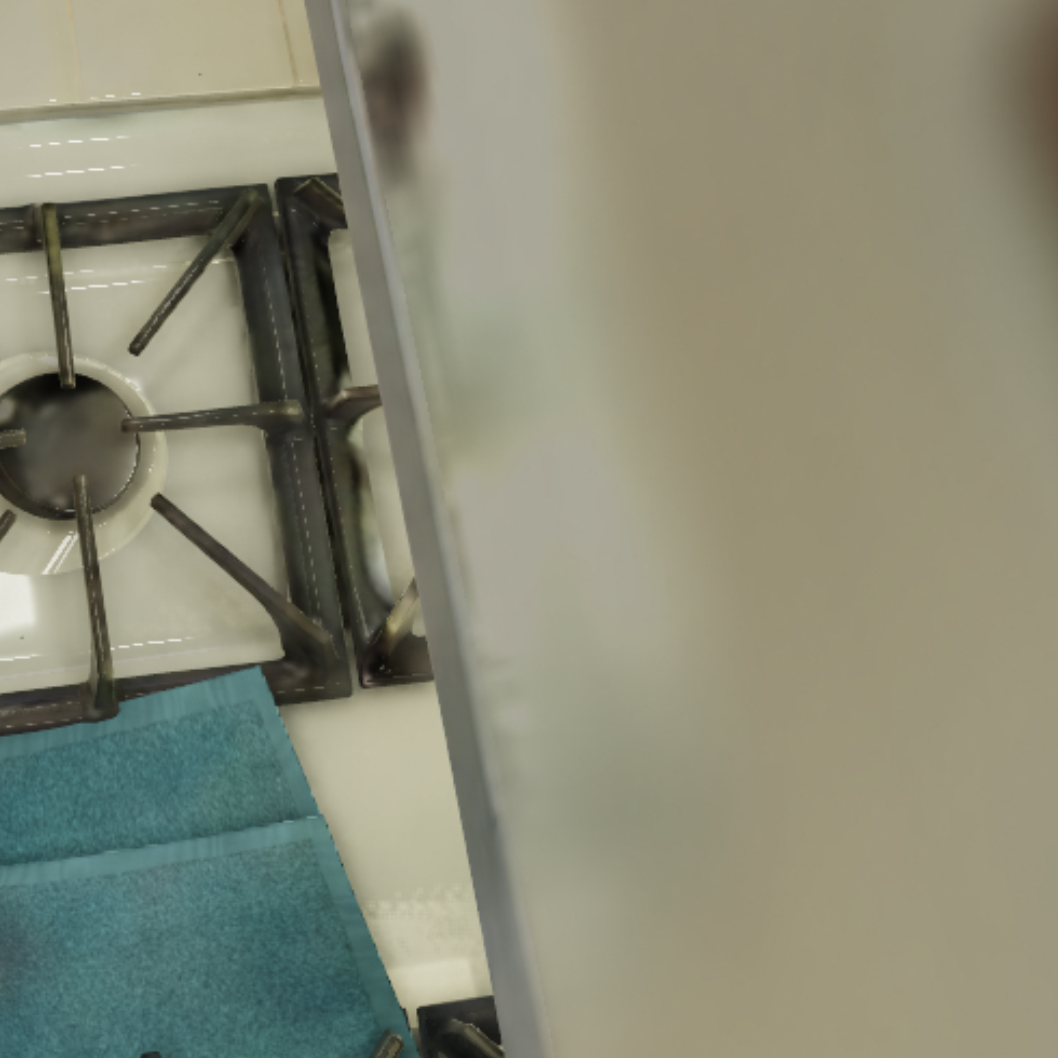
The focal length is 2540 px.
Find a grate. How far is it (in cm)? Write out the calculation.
Pixel: (327, 357)
Edges: (306, 175), (397, 684)
Apparent span = sqrt((397 - 306)^2 + (684 - 175)^2) = 517 px
Actual span: about 25.3 cm
Distance = focal length * actual span / apparent span = 2540 * 25.3 / 517 = 124.3 cm
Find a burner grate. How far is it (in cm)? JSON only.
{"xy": [251, 234], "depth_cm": 123.9}
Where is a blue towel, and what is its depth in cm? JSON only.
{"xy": [270, 987], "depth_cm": 106.4}
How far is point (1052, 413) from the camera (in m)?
0.453
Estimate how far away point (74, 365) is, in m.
1.216
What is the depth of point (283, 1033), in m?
1.055
